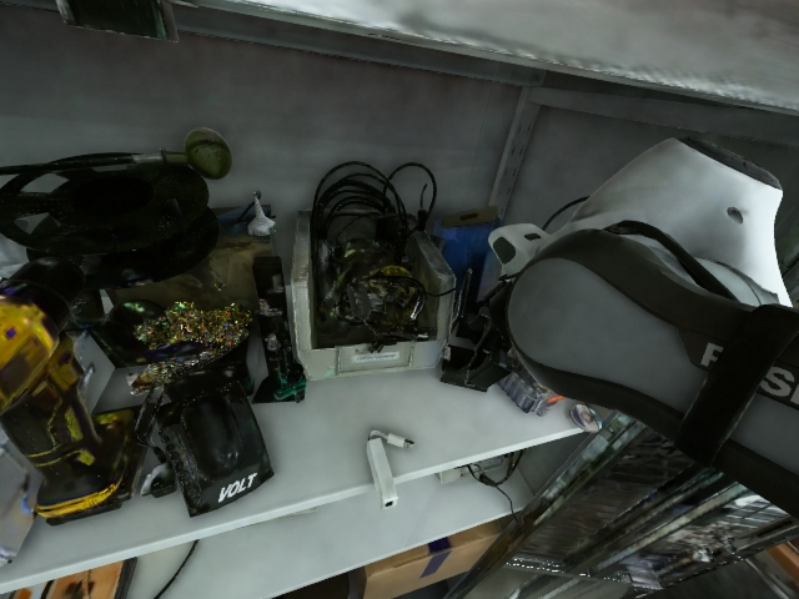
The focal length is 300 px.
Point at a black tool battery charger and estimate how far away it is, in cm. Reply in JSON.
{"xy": [204, 437], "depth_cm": 33.0}
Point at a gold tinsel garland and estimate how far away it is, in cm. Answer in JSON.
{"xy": [181, 363], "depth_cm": 33.6}
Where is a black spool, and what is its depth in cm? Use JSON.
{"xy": [170, 207], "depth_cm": 36.9}
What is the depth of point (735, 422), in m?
0.105
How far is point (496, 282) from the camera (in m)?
0.501
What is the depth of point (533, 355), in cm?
17.9
